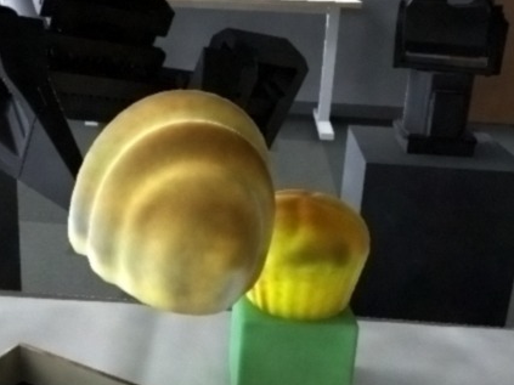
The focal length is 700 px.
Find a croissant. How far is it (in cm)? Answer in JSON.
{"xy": [181, 232], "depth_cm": 18.8}
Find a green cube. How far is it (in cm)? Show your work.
Position in the image: (299, 369)
Opposite edges: (229, 356), (354, 364)
Apparent span = √((354 − 229)² + (364 − 356)²) = 125 px
Real span ≈ 6.9 cm
Distance from the camera = focal length × real span ÷ apparent span = 700 × 6.9 ÷ 125 = 38.6 cm
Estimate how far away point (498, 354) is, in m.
0.445
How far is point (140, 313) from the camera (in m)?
0.477
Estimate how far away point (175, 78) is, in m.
0.317
